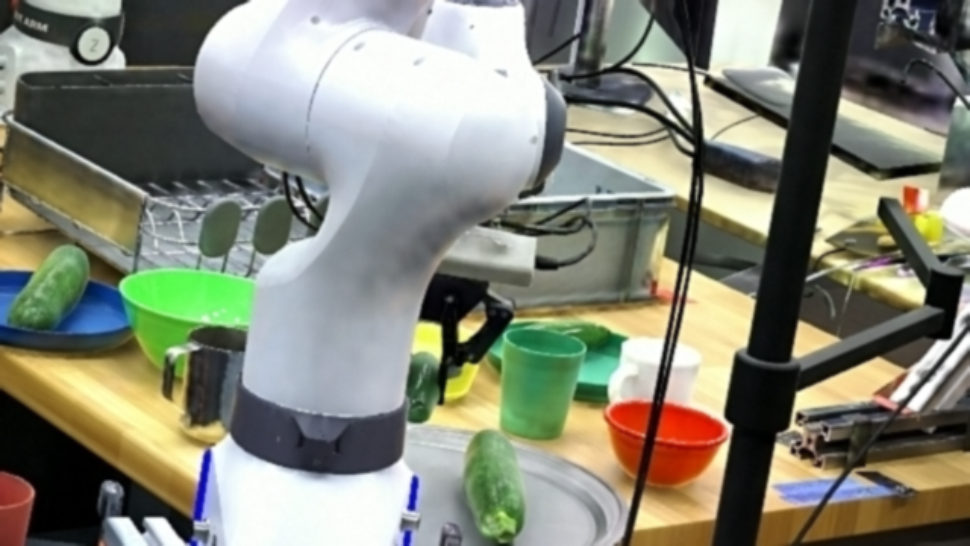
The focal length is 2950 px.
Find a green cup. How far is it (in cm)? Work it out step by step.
Location: (555, 358)
Endpoints: (501, 381), (575, 387)
Apparent size = √((575 − 501)² + (387 − 381)²) = 74 px
Actual size ≈ 6.6 cm
Depth = focal length × actual size ÷ apparent size = 2950 × 6.6 ÷ 74 = 263.1 cm
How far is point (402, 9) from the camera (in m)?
1.948
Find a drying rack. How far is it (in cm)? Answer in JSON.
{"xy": [67, 176], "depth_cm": 285.0}
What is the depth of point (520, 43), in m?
2.277
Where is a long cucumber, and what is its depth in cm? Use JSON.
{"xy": [59, 299], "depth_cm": 267.4}
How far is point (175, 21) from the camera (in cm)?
388.4
